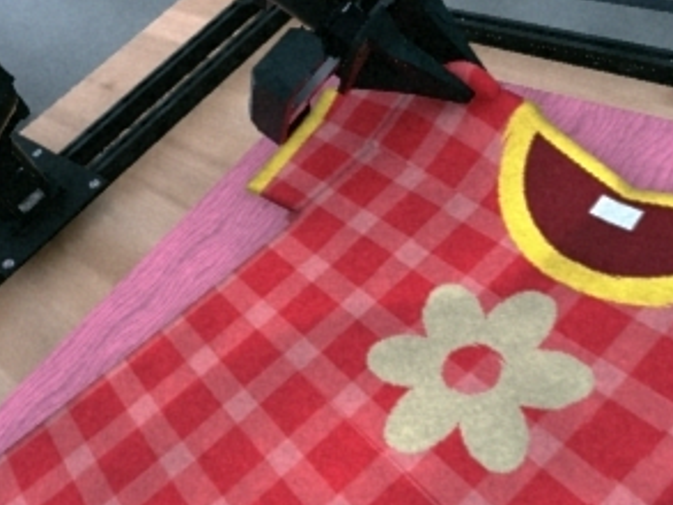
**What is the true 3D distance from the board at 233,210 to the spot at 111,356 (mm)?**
My estimate is 119 millimeters.

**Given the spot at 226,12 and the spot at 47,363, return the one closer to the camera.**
The spot at 47,363.

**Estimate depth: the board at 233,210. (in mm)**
Roughly 461 millimeters.

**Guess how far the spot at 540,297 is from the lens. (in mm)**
Approximately 346 millimeters.

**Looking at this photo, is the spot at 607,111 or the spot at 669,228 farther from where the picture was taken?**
I'd go with the spot at 607,111.

